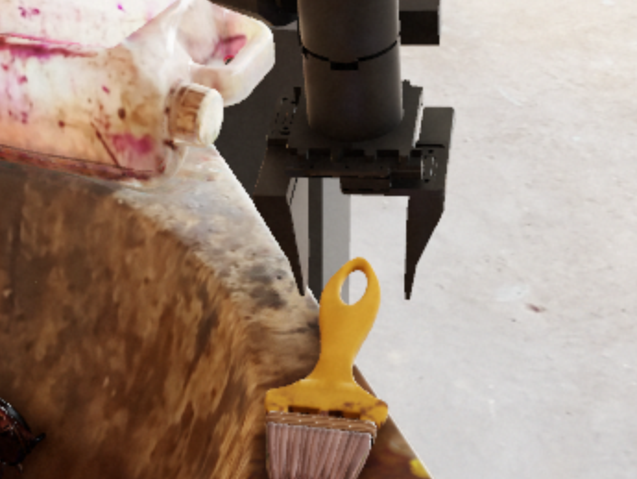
How far is the spot at (93,93) from me, looking through this camera, in inches? Round it.
40

what is distance of the yellow handled paintbrush at (340,455) to the camera
Give it in inches. Round it.
32

I'm wondering how far the spot at (298,261) is from the yellow handled paintbrush at (340,455). Give it in inches. Round it.
5

Between the spot at (288,385) and the spot at (78,298), which is at greater depth?
spot at (78,298)

What's the camera's distance to the spot at (229,396), in inches? Round it.
37

What's the as-the-crow-flies distance from the spot at (19,274) to the spot at (288,385), in inches? Round it.
14

Find the depth of the spot at (436,148). Give it in inches. Round it.
34

If I'm looking through this camera, how far away is the spot at (298,261), in inches? Round it.
34

